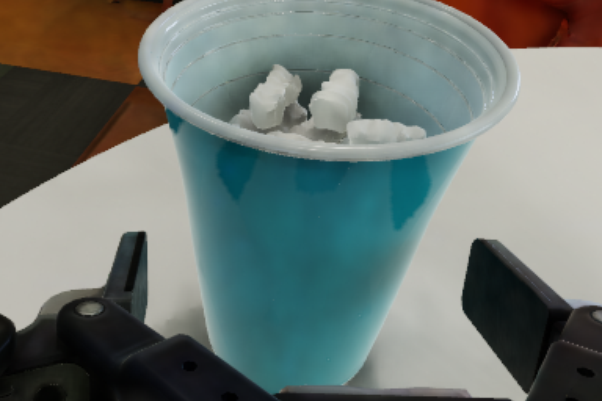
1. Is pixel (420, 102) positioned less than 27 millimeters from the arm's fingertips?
No.
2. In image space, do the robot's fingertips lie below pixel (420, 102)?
Yes.
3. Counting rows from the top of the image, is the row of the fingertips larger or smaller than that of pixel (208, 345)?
Smaller.
